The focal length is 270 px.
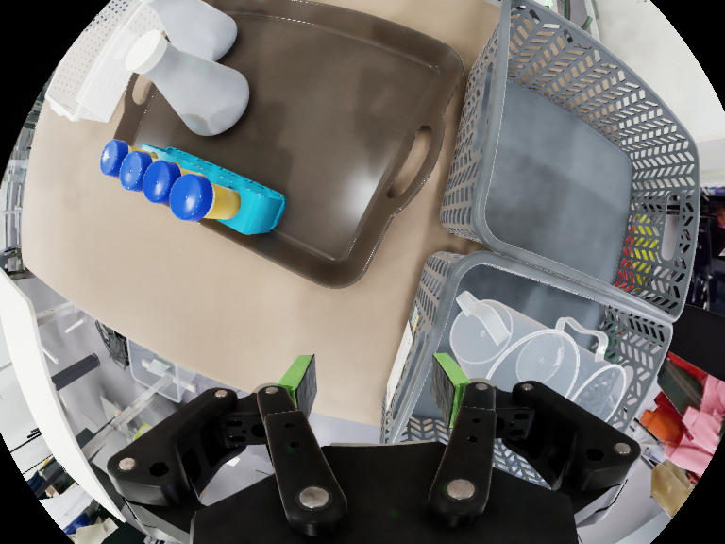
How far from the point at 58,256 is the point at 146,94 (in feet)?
1.205

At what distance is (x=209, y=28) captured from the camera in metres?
0.182

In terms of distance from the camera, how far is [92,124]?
0.823 feet

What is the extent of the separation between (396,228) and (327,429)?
4.676 ft

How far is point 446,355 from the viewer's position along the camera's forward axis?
0.429ft

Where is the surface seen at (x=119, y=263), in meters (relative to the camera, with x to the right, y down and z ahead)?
(-0.357, -0.012, 0.289)

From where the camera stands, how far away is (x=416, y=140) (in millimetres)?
256

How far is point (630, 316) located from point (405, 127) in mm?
355

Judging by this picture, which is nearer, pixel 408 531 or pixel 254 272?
pixel 408 531

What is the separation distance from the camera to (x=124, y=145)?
0.156 m

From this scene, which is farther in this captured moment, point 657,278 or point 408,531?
point 657,278

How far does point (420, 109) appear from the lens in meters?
0.245

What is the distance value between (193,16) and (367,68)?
20.7 centimetres

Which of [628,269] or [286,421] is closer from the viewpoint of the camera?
[286,421]

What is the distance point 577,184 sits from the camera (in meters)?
0.252

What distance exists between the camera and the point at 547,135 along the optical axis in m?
0.244

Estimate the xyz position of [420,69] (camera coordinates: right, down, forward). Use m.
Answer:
(0.064, -0.221, 0.237)
